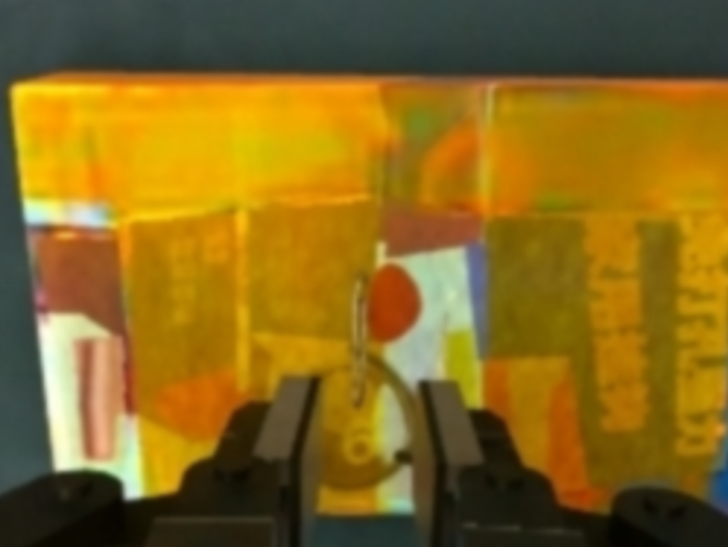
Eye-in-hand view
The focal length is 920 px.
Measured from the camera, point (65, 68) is 20.0 cm away.
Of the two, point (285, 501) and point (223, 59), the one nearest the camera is point (285, 501).
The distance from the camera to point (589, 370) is 18.1 cm.
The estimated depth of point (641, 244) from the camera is 17.5 cm.
